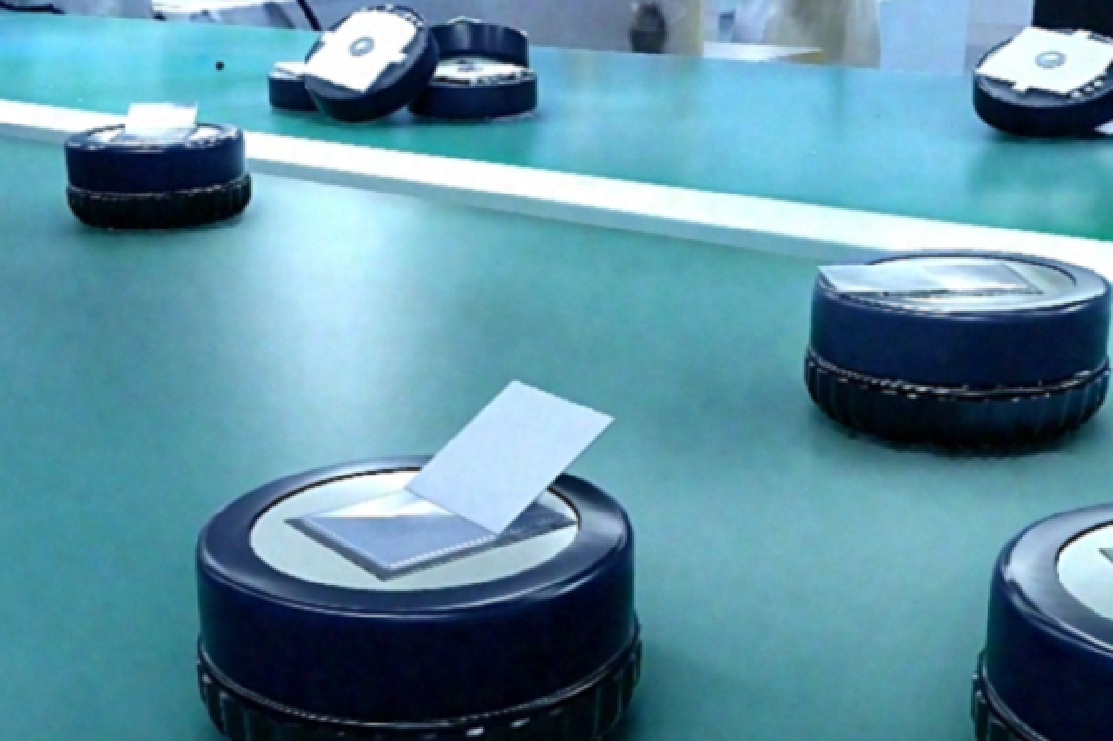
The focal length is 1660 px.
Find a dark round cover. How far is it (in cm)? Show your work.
Pixel: (1069, 403)
Endpoints: (809, 391), (1101, 405)
Span in pixels = sqrt((1101 - 809)^2 + (405 - 391)^2) = 292 px
Real span ≈ 5.1 cm
Distance = focal length * real span / span in pixels = 1660 * 5.1 / 292 = 29.0 cm
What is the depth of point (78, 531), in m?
0.27
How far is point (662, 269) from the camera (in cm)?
43.2
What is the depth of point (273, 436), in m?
0.31
